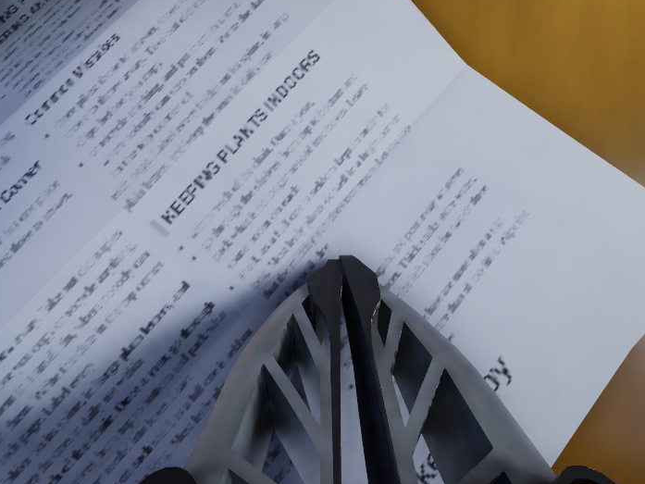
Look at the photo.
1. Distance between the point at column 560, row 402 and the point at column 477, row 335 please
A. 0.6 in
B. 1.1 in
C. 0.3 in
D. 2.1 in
B
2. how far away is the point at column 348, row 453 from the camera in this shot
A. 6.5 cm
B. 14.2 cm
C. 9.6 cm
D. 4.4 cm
C
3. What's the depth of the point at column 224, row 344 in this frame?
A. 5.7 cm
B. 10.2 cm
B
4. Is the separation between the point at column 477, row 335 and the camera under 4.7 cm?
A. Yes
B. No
B
